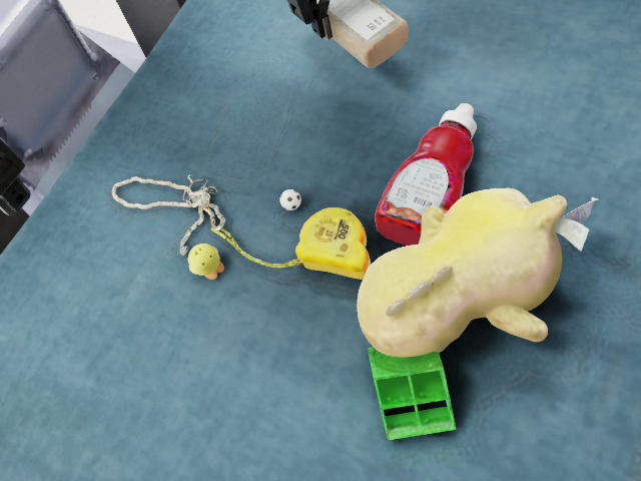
Question: In three-dimensional space, how far apart are the knotted rope at x=198, y=193 and the yellow plush toy at x=488, y=239?
Answer: 13.5 inches

Question: Calculate the distance from the yellow tape measure at x=347, y=244 to the small yellow toy at x=200, y=259.
Answer: 6.2 inches

Question: distance from camera to the spot at pixel x=576, y=131?
Answer: 33.4 inches

Question: Any idea how far the green compartment box at x=427, y=385 is from the spot at pixel x=576, y=131?
Answer: 13.4 inches

Question: distance the spot at pixel x=397, y=94 and the spot at pixel x=161, y=93
Answer: 11.7 inches

